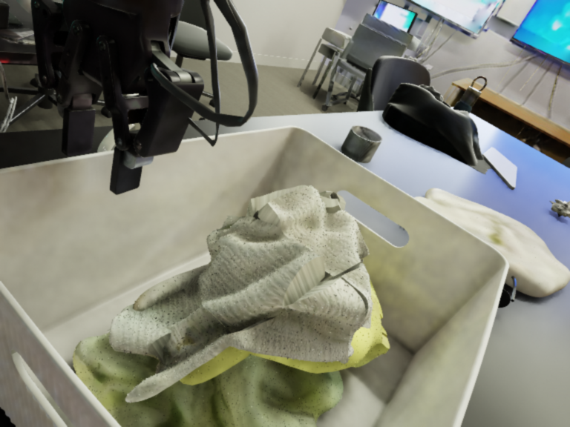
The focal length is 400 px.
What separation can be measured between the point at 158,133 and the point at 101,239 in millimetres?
143

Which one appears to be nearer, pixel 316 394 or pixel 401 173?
pixel 316 394

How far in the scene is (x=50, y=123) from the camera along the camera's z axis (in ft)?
6.251

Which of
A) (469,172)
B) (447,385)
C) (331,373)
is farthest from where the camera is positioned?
(469,172)

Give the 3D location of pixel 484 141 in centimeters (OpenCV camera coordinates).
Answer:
(83.9, -30.5, 170.2)

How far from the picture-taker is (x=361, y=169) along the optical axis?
47.7 cm

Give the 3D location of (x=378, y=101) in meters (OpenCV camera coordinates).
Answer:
(0.383, -0.462, 1.661)

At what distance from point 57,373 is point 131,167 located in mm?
146

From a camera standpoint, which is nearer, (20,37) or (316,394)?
(316,394)

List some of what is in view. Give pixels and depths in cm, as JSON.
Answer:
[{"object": "white rectangular slab", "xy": [493, 159], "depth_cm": 144.3}, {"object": "dark bottle", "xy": [462, 104], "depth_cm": 167.0}, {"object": "black jacket", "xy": [436, 122], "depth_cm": 128.6}, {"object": "grey cloth", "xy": [276, 288], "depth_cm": 25.7}]

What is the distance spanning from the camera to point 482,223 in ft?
2.706

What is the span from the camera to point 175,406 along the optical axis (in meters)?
0.310

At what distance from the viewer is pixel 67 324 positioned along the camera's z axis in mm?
357

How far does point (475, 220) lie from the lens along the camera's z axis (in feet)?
2.698

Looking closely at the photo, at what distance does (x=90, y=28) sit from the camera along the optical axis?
0.253 m

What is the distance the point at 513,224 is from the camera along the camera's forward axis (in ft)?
2.911

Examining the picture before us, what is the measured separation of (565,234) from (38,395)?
4.162ft

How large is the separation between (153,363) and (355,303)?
173 mm
